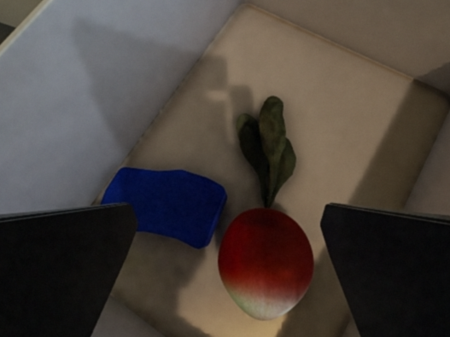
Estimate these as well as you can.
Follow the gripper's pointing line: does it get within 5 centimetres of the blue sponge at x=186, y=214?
no
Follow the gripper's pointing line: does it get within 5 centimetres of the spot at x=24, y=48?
no
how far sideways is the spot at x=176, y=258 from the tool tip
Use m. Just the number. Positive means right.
-0.057
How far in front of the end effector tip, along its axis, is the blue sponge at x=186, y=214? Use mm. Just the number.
95
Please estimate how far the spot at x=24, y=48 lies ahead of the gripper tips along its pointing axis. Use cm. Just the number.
9.4
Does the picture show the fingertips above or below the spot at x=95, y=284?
above
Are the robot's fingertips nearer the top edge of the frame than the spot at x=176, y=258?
yes
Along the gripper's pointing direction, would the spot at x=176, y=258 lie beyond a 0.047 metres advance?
yes
